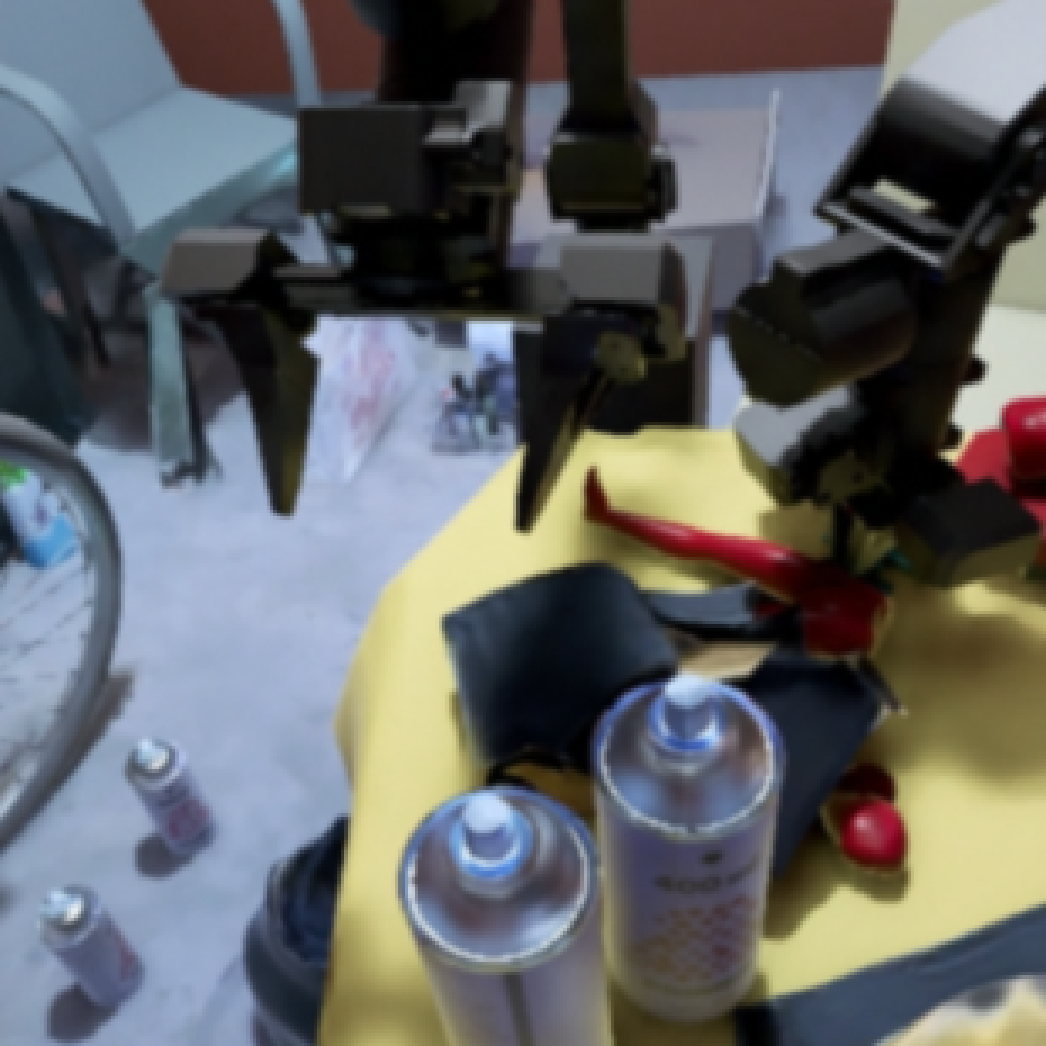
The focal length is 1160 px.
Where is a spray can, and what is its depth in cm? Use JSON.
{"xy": [470, 926], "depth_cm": 37.3}
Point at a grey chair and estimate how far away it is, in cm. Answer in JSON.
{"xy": [72, 79], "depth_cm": 188.9}
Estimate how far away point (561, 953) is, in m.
0.38
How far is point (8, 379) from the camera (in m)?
1.91
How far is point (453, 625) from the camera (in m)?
0.63
